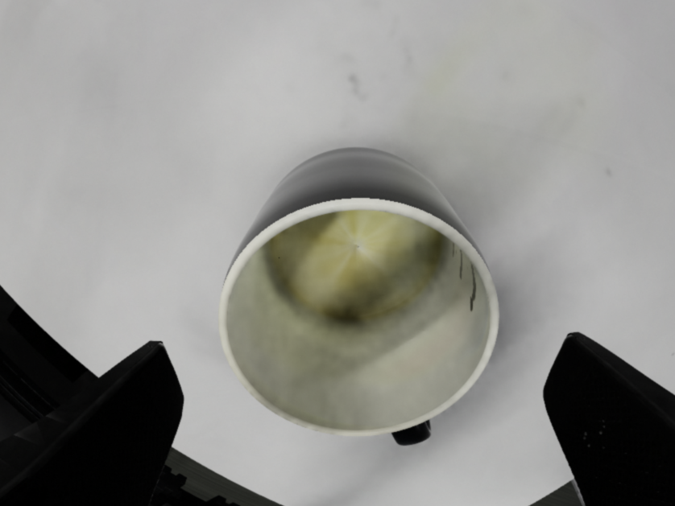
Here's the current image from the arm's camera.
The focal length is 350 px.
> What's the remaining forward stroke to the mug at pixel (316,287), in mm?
99
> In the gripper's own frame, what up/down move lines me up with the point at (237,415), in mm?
139 down
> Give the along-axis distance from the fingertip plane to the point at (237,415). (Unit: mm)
108
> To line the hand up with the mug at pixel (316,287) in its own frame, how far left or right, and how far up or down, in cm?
2.1 to the left / 2.7 down
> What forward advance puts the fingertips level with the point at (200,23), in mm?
111
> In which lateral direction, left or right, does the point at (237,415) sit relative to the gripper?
left
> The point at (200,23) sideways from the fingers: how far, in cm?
7.7 to the left
